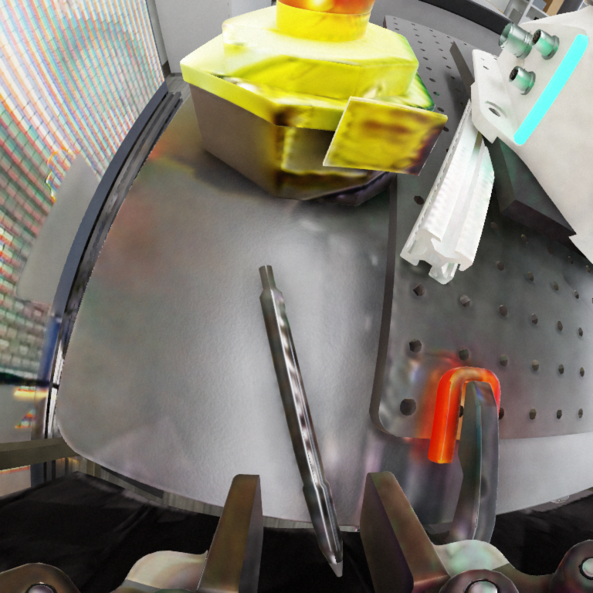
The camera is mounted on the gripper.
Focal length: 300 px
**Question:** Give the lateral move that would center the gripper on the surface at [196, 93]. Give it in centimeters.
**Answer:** 5.2 centimeters to the left.

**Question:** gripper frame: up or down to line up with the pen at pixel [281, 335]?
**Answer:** Up.

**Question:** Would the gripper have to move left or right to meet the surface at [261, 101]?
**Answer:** Left.

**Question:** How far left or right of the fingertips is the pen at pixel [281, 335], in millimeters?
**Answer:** 10 millimeters to the left.

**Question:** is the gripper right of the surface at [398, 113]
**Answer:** No.

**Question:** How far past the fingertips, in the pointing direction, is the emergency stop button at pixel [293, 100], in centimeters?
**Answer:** 2.2 centimeters.

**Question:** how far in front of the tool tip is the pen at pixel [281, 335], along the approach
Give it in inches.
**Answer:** 2.0 inches.

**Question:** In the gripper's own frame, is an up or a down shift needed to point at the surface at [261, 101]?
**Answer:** Up.

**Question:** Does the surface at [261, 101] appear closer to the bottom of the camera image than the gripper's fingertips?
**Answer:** No.

